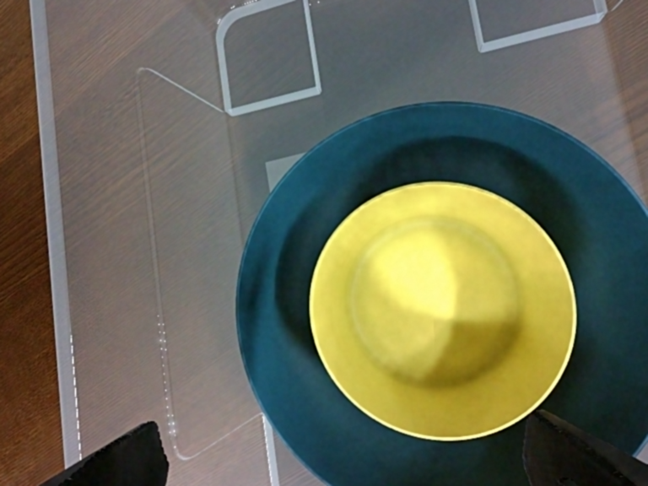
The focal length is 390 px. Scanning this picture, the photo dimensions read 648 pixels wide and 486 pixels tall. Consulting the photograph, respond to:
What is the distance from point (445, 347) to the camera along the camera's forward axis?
22.0 centimetres

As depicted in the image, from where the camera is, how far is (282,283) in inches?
9.24

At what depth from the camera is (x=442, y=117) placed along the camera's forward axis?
19.8 centimetres

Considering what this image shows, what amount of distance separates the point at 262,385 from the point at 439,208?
0.440ft

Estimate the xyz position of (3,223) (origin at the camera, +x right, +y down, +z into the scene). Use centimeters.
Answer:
(-26.6, -1.6, 32.2)

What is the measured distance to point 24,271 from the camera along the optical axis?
0.31m

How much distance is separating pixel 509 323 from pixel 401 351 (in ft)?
0.20

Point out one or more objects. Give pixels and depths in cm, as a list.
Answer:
- yellow small bowl (468,319): 21.8 cm

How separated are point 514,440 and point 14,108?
0.44 meters

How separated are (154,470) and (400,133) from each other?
0.608 ft

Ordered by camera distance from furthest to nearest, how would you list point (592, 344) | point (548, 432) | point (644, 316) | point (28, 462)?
point (28, 462) > point (592, 344) > point (644, 316) > point (548, 432)

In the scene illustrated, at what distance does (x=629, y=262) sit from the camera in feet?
0.60

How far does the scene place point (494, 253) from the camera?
21.5cm

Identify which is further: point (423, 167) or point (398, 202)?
point (423, 167)

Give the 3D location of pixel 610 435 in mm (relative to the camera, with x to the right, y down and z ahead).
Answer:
(129, 87, 175)

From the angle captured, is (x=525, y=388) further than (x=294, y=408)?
No

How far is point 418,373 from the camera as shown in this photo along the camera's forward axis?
221mm

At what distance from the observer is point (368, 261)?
0.23 meters
